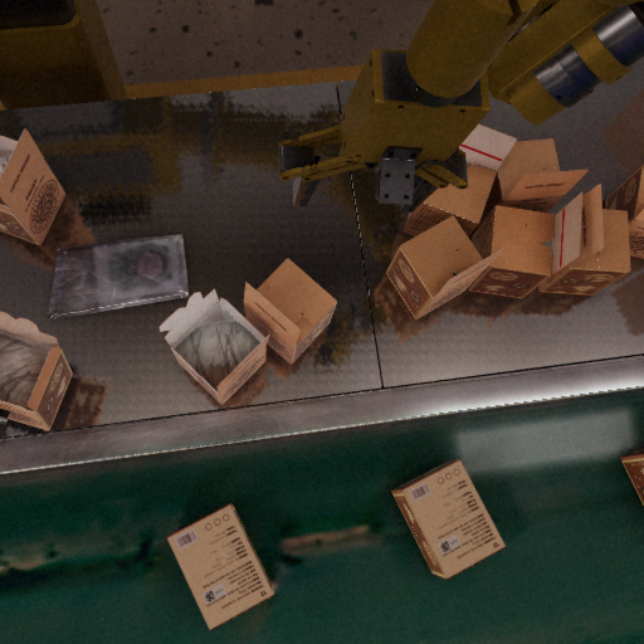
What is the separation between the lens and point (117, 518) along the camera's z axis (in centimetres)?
85.9

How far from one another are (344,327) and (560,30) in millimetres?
443

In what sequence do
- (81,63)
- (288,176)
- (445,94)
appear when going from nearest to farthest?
(445,94)
(288,176)
(81,63)

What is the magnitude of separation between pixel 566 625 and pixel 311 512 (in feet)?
1.036

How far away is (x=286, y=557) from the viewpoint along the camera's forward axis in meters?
0.864

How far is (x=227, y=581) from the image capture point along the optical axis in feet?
2.575

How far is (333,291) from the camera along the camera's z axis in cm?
94.0

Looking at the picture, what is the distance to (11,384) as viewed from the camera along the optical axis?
76.7 centimetres

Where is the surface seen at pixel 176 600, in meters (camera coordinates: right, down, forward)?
(-0.160, 0.307, 0.845)

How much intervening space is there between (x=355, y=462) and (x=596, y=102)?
58.0cm

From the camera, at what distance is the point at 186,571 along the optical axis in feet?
2.573

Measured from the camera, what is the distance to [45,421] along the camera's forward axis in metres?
0.816

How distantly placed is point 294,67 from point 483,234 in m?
1.093

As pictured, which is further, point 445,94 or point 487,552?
point 487,552

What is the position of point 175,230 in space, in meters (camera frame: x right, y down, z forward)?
(-0.180, -0.112, 0.943)

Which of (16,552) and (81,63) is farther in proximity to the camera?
(81,63)

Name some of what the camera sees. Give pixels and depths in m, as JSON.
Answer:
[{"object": "closed tan box", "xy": [225, 552], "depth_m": 0.791}]

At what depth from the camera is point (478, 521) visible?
0.818 metres
